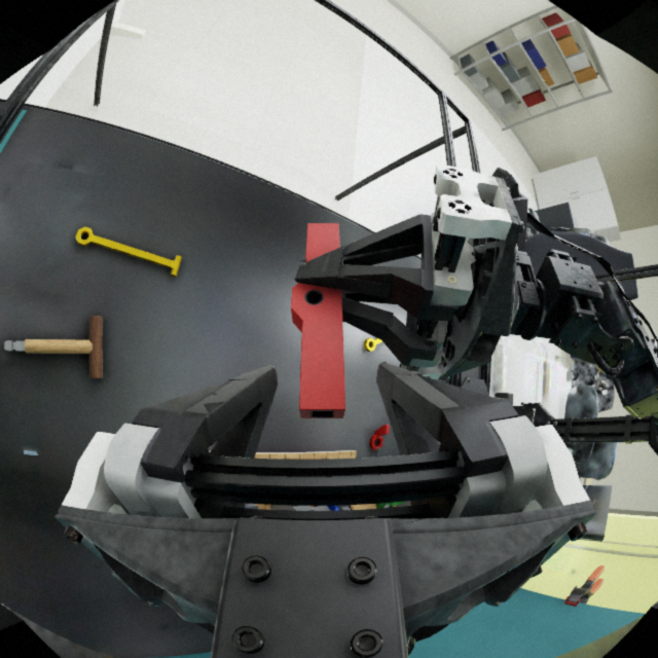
**depth check: the red bar at (320, 391) beyond the rod at (122, 248)? Return a boolean.**
False

**depth check: the spot at (125, 252) beyond the spot at (410, 554)? Return a boolean.**
True

**depth check: the spot at (568, 451) beyond the spot at (282, 434)? Return a boolean.**
False

**depth check: the spot at (157, 326) beyond the spot at (457, 425)? Return a boolean.**
True

**How far is the spot at (564, 607) from where the picture was taken?**
~0.37 m

**dist the red bar at (320, 391) to the rod at (122, 248)?**
~0.29 m

